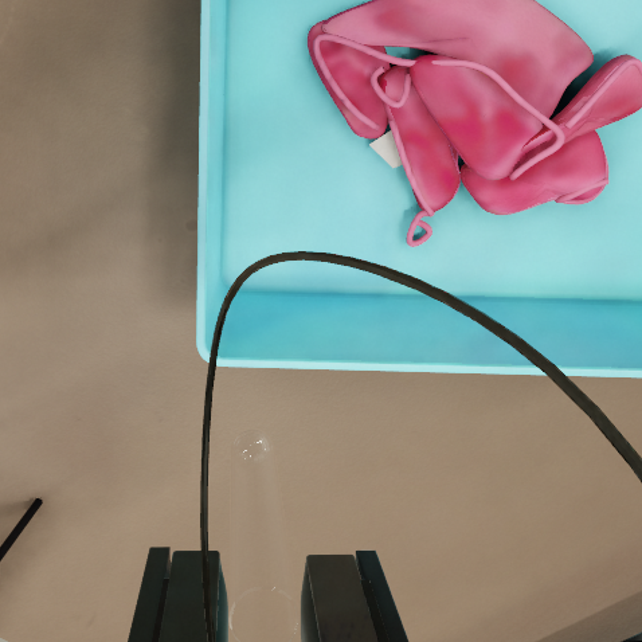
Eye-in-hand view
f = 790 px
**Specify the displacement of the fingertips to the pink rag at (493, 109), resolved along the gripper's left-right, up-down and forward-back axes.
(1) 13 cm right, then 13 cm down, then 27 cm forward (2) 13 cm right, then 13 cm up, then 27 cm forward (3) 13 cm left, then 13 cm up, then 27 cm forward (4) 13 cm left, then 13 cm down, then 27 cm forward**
2

